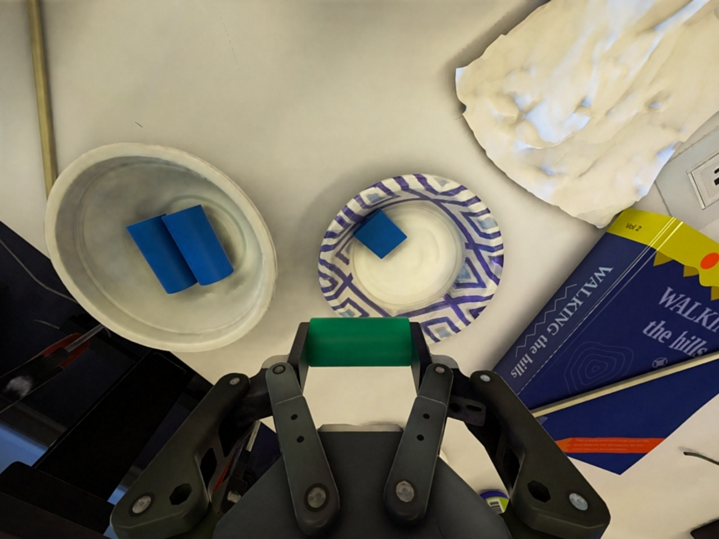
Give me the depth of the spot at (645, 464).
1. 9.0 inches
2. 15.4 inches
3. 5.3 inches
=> 2
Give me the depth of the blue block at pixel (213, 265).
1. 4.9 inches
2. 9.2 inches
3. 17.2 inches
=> 2
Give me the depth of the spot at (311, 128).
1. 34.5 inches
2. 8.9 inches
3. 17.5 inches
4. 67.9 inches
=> 2
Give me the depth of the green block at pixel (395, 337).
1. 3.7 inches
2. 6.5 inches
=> 2
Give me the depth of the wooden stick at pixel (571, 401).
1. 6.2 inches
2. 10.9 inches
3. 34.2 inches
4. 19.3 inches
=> 2
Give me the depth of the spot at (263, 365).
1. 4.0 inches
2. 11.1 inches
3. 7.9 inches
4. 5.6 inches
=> 4
